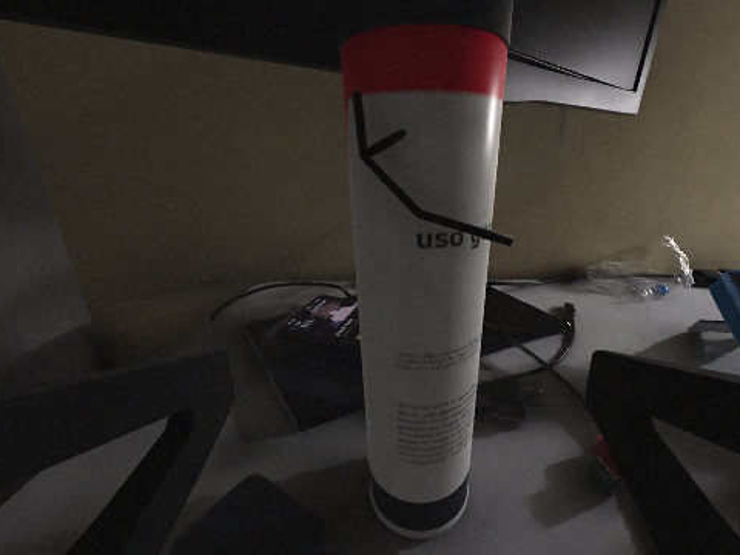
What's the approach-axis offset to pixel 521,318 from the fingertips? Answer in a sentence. Counting only the direction the gripper points, pixel 521,318 is ahead of the jaw tips by 23.9 centimeters.
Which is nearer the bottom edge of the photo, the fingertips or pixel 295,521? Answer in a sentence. Pixel 295,521 is nearer the bottom of the photo than the fingertips.
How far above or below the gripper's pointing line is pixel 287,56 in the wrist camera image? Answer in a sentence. To line the gripper up with pixel 287,56 in its own frame, it must move 9.3 centimeters up.
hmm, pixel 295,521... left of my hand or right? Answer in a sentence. To line up with pixel 295,521, the gripper must shift left.
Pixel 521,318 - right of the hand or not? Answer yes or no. yes
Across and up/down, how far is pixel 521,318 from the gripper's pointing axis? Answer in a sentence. Aligning the claw with pixel 521,318 in gripper coordinates takes 11.4 centimeters right and 9.0 centimeters down.
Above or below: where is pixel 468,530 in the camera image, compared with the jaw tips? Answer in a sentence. In the camera image, pixel 468,530 is below the jaw tips.
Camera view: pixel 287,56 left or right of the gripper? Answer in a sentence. To bring the tool in line with pixel 287,56, nudge it left.
